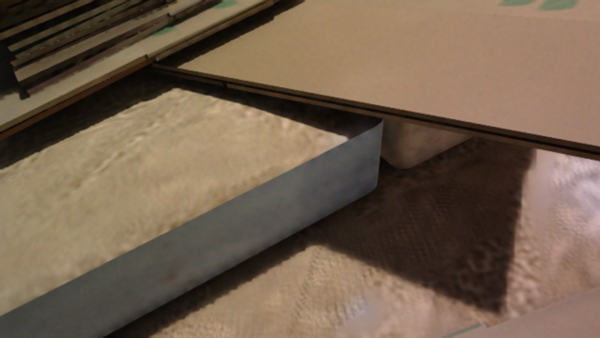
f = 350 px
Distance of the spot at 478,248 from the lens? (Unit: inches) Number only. 7.9
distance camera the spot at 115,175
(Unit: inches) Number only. 7.2
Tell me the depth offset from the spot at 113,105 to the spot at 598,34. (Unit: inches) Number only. -1.9
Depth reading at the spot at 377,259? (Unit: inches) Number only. 8.2
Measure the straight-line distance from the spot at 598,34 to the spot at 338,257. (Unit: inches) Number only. 7.0
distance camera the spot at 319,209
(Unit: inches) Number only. 8.6
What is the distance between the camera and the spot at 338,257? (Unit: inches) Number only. 8.4
